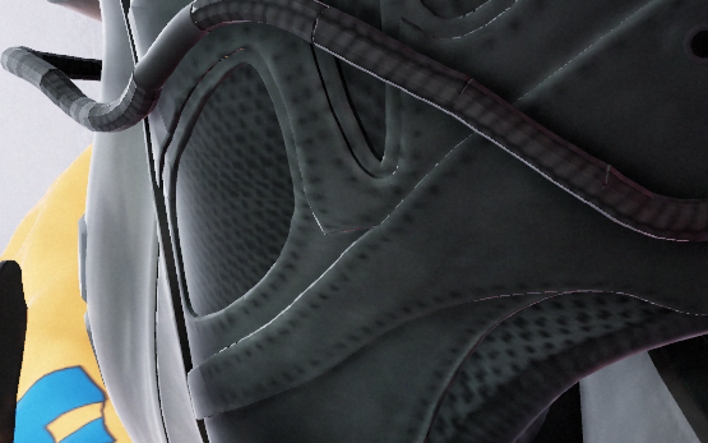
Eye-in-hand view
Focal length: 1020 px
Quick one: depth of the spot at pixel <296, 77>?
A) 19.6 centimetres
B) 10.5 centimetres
B
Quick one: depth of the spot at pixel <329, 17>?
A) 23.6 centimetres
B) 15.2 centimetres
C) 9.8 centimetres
C
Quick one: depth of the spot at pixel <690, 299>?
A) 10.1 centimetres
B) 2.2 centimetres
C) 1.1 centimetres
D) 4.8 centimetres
A
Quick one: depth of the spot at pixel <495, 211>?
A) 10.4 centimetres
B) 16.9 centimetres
A
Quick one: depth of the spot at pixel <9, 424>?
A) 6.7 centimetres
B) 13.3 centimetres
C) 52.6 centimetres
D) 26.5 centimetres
B
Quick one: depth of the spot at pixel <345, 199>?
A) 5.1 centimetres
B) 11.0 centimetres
B
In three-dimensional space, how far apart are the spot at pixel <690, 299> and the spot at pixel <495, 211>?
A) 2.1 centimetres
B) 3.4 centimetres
A
